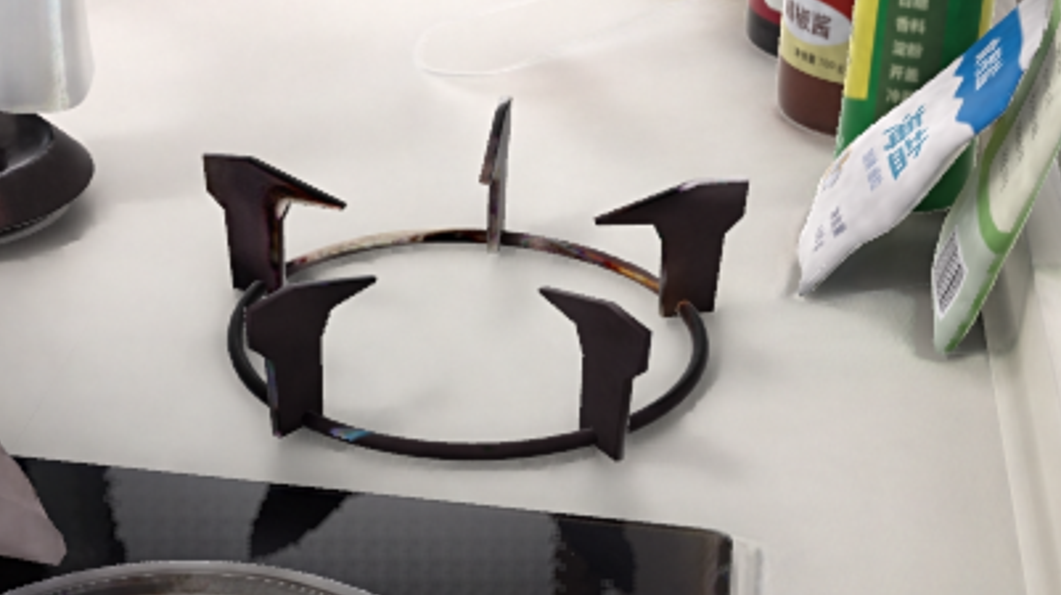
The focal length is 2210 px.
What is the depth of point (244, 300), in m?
0.946
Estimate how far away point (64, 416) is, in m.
0.876
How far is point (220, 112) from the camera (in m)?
1.156
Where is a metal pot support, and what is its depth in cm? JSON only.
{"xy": [607, 339], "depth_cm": 81.9}
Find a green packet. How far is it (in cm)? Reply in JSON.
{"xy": [980, 249], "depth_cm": 89.1}
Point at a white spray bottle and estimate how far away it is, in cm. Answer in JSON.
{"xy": [25, 59], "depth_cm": 101.0}
